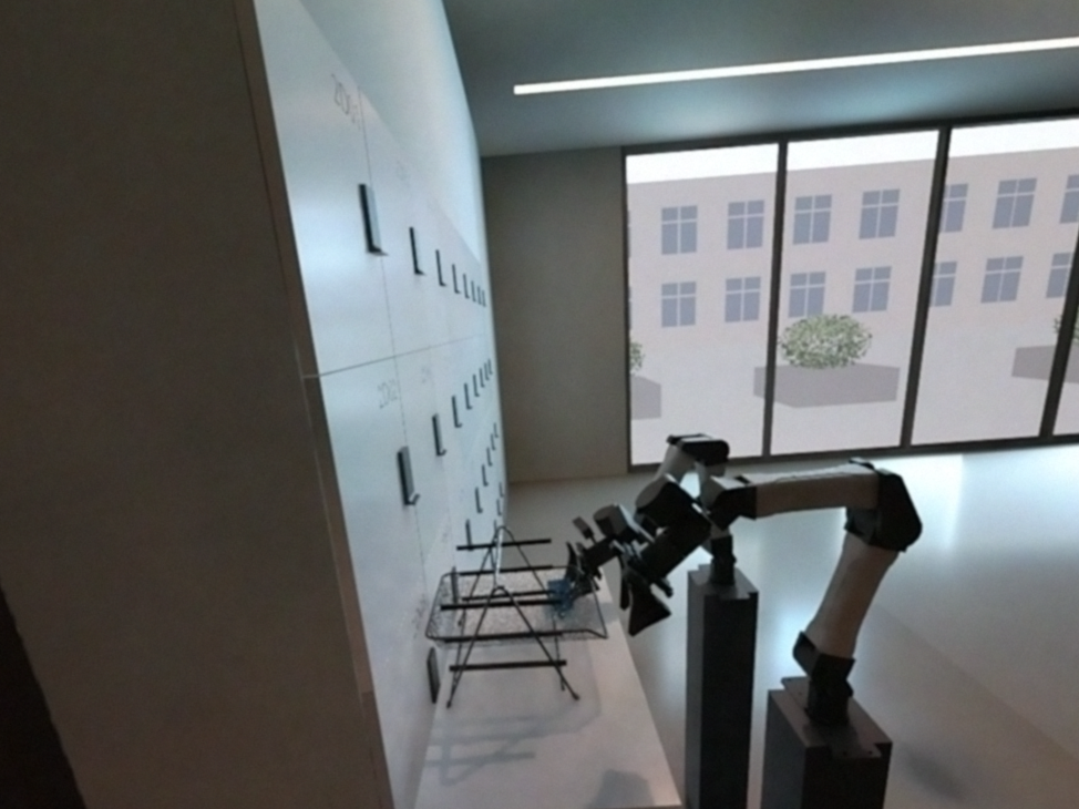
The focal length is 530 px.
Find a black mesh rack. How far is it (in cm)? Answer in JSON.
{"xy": [520, 636], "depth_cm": 96.7}
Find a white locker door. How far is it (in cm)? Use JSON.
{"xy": [386, 562], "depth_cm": 83.2}
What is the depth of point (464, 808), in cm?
79.1
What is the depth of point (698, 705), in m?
1.46
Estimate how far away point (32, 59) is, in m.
0.53
